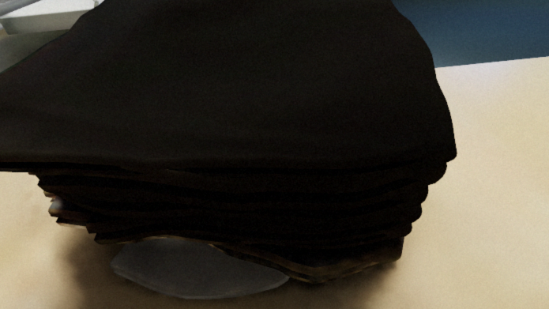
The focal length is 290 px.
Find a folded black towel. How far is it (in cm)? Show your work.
Position in the image: (274, 231)
Endpoints: (86, 230), (410, 223)
Span in pixels = √((410 - 86)² + (230 - 223)²) = 324 px
Actual span ≈ 13.5 cm
Depth = focal length · actual span / span in pixels = 290 · 13.5 / 324 = 12.1 cm
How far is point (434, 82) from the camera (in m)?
0.106
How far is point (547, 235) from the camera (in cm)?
15.8
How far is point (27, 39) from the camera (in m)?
0.598
